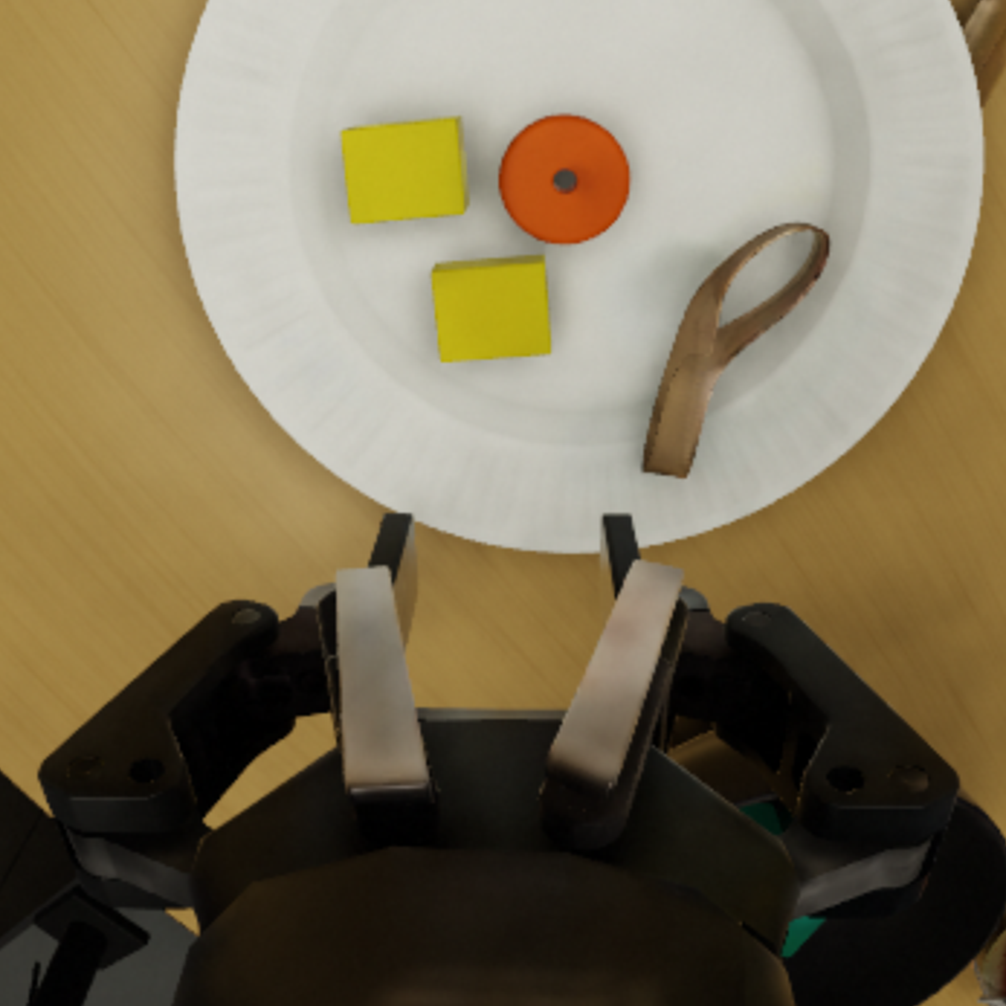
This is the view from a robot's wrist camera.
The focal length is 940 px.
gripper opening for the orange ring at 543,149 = 36 mm
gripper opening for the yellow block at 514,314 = 32 mm
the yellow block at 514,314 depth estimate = 260 mm
